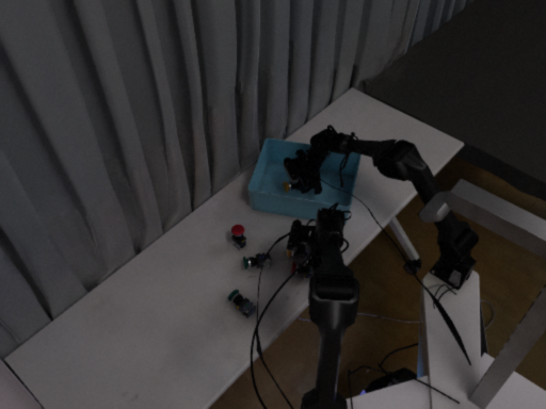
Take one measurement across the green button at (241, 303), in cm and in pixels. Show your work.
Actual size ≈ 8.2 cm
Edge pixels: (230, 293), (252, 313)
Size in pixels = √((252 - 230)² + (313 - 293)²) = 30 px
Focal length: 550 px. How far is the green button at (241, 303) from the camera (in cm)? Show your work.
Distance = focal length × actual size / size in pixels = 550 × 8.2 / 30 = 150.3 cm
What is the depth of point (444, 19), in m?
2.48
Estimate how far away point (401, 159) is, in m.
1.39
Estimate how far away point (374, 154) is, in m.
1.42
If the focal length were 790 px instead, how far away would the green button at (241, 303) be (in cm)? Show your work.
Distance = focal length × actual size / size in pixels = 790 × 8.2 / 30 = 215.9 cm
